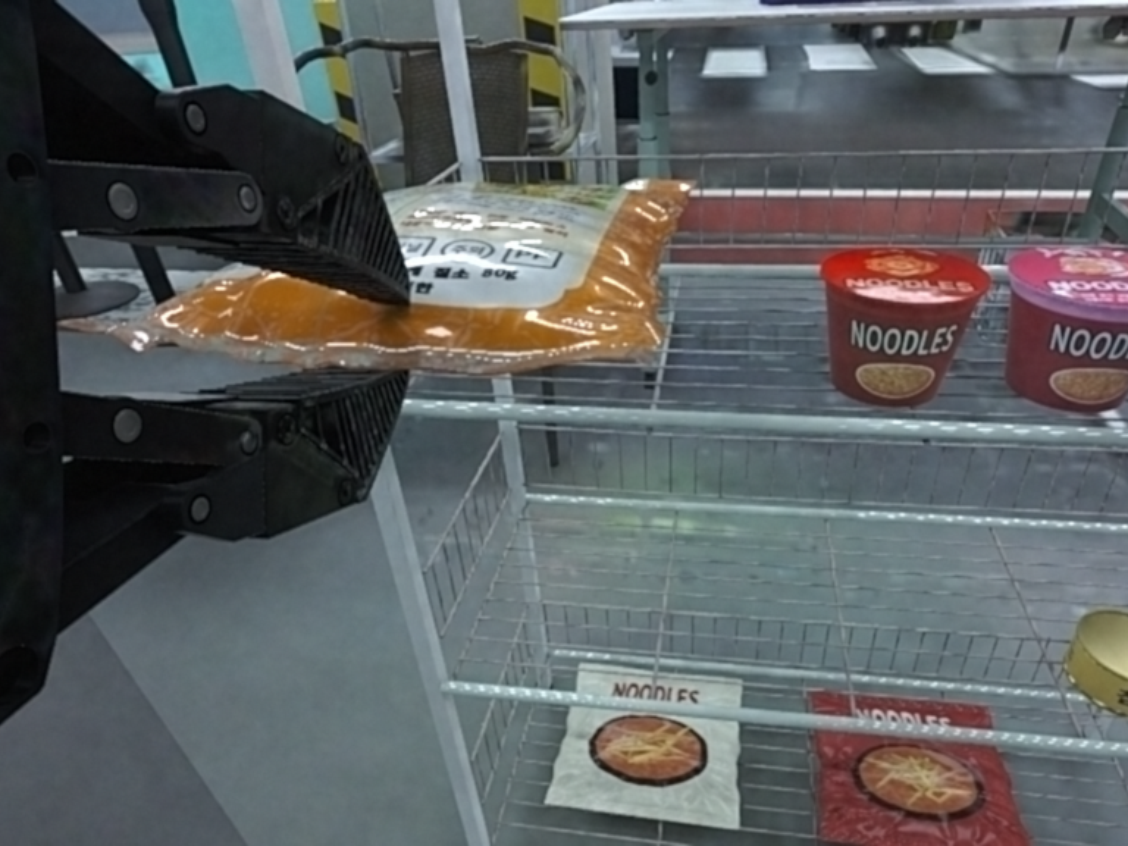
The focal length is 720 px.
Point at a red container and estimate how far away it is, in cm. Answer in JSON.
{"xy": [1121, 301], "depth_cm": 37.0}
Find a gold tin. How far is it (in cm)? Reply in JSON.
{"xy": [1119, 679], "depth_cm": 53.5}
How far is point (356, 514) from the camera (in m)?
1.298
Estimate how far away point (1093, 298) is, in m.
0.375
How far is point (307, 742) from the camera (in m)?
0.913
